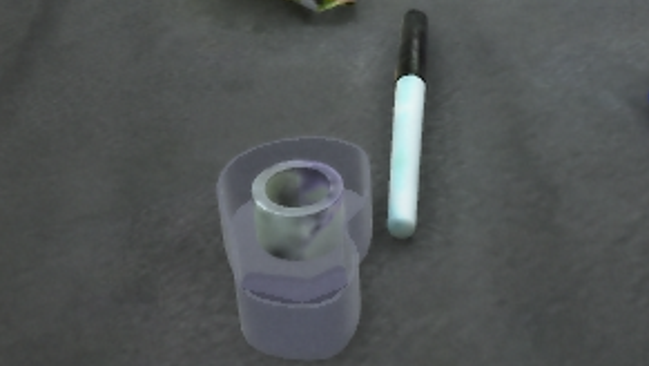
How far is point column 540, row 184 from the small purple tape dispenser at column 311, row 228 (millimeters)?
89
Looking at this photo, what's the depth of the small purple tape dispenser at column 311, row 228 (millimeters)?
343
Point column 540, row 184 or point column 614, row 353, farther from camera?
point column 540, row 184
